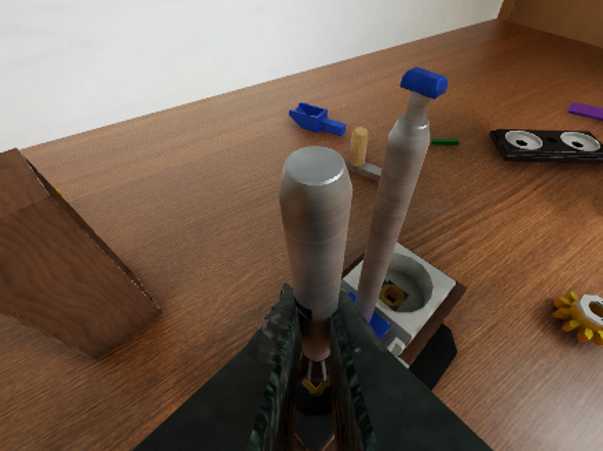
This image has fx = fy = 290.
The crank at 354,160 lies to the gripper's right.
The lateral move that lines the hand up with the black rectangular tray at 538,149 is 26.3 cm to the right.
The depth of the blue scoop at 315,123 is 38.5 cm.
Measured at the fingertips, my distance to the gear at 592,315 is 22.1 cm.
